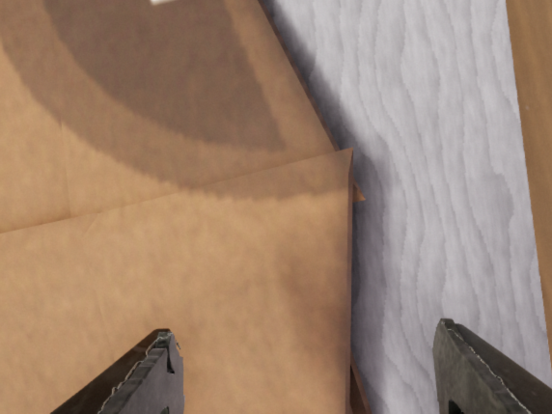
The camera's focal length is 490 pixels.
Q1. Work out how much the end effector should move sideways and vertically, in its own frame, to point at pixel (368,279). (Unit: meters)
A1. Right 0.017 metres, then down 0.011 metres.

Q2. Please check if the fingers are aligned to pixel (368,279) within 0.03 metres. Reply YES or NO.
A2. YES.

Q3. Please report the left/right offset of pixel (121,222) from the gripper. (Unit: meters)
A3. Left 0.046 metres.

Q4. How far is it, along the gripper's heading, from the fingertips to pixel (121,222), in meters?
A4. ~0.035 metres.

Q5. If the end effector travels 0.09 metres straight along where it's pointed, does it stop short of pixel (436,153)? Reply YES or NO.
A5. NO.

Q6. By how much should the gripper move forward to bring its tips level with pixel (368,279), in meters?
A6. ~0.036 metres.

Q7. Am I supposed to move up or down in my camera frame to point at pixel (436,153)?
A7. Up.

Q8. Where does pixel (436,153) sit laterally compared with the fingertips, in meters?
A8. Right 0.035 metres.

